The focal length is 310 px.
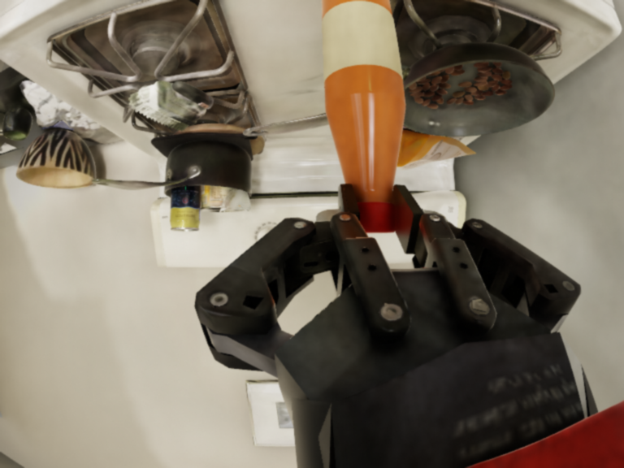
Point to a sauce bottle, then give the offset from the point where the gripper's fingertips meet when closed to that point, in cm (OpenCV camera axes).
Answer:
[360,92], offset (-0.7, -5.5, -2.1)

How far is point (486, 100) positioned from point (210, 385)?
1.05 m

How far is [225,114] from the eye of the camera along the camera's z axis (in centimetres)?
53.4

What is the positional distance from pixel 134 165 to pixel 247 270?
1070 millimetres

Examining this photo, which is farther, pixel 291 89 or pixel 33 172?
pixel 33 172

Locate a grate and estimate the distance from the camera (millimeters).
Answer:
(58, 65), 225 millimeters

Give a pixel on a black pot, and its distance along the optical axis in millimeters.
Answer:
[181, 163], 469 millimeters

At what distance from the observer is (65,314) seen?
0.91 meters

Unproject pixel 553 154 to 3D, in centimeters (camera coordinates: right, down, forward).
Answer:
(40.0, -13.1, 38.6)

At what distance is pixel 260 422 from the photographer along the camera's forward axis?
2.868 ft

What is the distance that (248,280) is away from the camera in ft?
0.29

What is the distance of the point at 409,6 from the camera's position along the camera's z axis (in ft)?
0.71

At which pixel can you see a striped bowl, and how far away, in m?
(51, 166), 0.664 m

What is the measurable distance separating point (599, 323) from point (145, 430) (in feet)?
4.43

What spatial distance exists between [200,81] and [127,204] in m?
0.72

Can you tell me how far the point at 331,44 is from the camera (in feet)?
0.51

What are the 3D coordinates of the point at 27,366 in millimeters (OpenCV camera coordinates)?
(-1330, 617, 895)

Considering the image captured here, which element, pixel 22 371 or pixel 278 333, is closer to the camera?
pixel 278 333

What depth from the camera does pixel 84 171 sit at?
0.77 m

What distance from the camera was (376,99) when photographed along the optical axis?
5.77 inches
